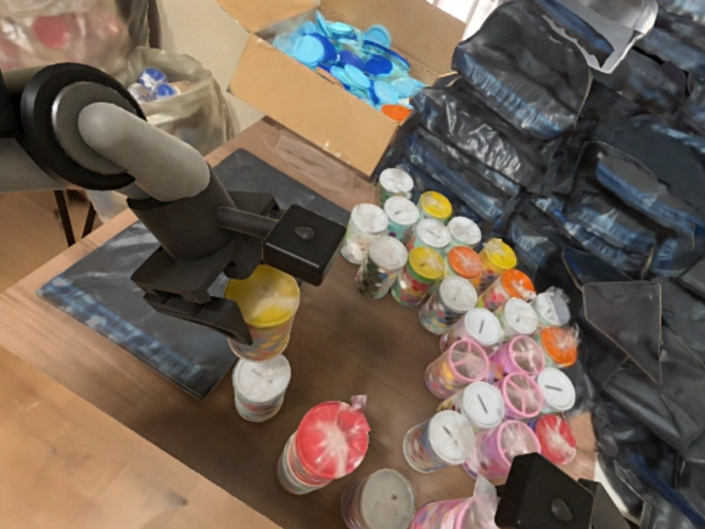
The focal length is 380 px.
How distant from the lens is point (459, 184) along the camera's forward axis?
678 millimetres

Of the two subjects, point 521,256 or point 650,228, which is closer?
point 650,228

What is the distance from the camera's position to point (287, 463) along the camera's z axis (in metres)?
0.384

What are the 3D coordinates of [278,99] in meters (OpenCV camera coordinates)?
(-0.135, -0.318, 0.758)

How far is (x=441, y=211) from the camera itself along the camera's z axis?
64.7 cm

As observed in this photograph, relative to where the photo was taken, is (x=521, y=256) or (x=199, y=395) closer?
(x=199, y=395)

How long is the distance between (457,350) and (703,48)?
57.2 cm

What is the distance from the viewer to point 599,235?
59.9 cm

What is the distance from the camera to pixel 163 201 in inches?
9.64

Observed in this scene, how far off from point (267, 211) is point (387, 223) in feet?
1.099

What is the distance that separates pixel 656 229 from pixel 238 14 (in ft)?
2.767

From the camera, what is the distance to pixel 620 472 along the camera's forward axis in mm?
552

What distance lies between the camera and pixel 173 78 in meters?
1.113

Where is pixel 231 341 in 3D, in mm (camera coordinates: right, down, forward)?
(-112, 76, 376)

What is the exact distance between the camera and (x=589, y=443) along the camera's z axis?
1.789ft

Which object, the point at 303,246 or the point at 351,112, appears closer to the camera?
the point at 303,246

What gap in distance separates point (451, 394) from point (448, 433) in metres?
0.106
